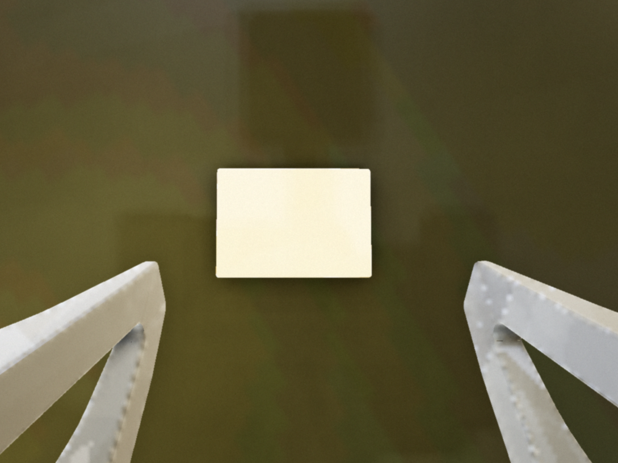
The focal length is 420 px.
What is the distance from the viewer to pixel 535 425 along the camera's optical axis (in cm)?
8.1

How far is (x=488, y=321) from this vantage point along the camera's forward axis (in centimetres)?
9.3

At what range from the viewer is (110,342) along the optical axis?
0.238 ft

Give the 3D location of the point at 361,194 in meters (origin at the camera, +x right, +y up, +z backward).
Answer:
(0.016, 0.012, -0.132)

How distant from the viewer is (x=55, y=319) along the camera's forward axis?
6.1cm

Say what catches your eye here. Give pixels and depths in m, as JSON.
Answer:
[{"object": "small flat rectangular block", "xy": [304, 237], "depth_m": 0.131}]

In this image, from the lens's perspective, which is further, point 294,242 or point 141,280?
point 294,242

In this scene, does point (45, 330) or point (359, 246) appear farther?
point (359, 246)

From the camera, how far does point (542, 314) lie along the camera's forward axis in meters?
0.07

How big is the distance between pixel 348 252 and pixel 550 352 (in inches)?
2.62

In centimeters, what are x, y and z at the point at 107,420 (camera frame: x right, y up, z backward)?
(-3.8, -3.5, -7.8)

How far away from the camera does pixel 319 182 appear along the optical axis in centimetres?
13.2

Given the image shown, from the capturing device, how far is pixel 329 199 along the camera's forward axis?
0.13 metres

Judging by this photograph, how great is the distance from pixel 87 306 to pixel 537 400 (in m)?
0.08

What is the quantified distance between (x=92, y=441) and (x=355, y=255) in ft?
0.27

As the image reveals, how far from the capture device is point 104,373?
8.3 cm

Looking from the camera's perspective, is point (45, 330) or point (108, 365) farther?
point (108, 365)
